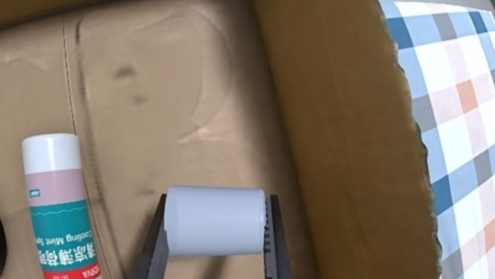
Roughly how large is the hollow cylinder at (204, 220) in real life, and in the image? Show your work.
Actual size ≈ 4.3 cm
Edges: (164, 220), (265, 220)
Apparent size = 265 - 164 = 101 px
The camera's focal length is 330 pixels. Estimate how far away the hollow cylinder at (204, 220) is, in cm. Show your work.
Distance from the camera = focal length × actual size / apparent size = 330 × 4.3 / 101 = 14.0 cm
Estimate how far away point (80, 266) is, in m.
0.143
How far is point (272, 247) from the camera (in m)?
0.125
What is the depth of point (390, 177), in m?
0.125
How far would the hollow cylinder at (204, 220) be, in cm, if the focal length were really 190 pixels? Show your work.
Distance from the camera = focal length × actual size / apparent size = 190 × 4.3 / 101 = 8.1 cm
